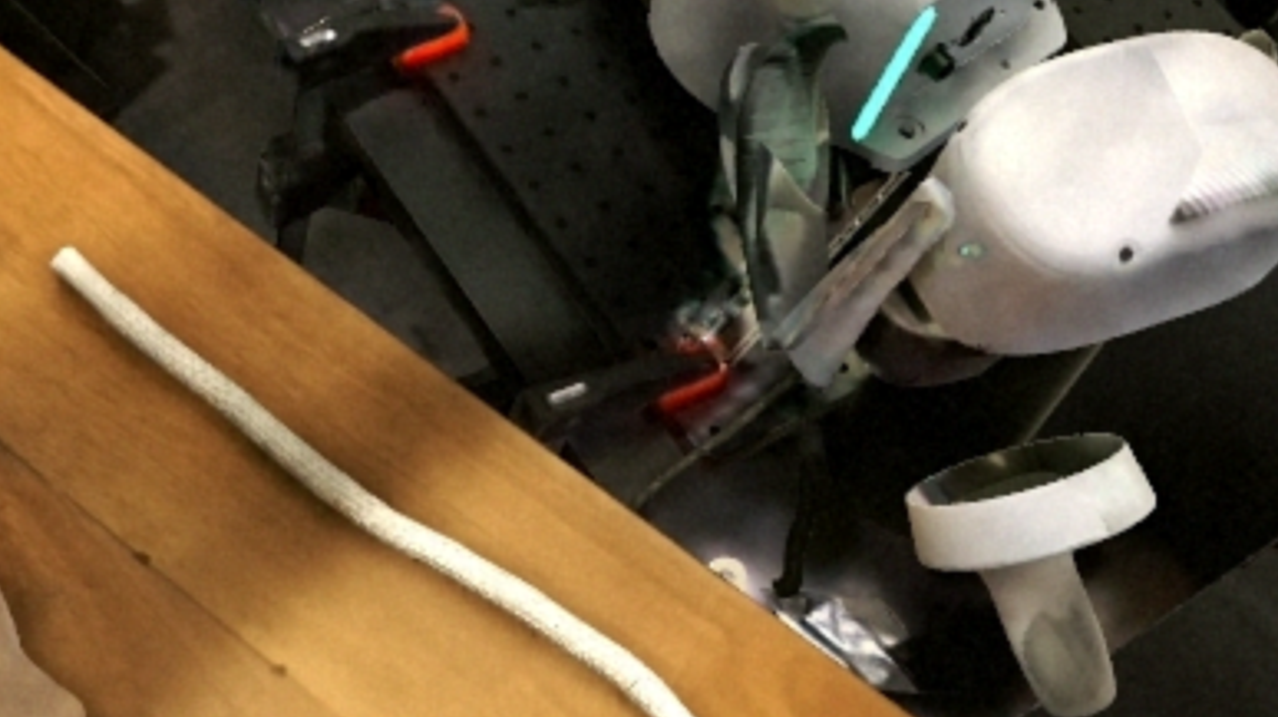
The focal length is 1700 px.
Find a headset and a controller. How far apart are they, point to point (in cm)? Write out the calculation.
Headset: pixel (1183, 203), depth ≈ 59.4 cm
Controller: pixel (956, 513), depth ≈ 62.9 cm
Difference across the image ≈ 13.3 cm
Depth difference = 62.9 − 59.4 = 3.5 cm
Distance = √(difference across the image² + depth difference²) = √(13.3² + 3.5²) = 13.8 cm
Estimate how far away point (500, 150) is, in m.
0.83
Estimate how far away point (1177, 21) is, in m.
0.97
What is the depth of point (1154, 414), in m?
0.83
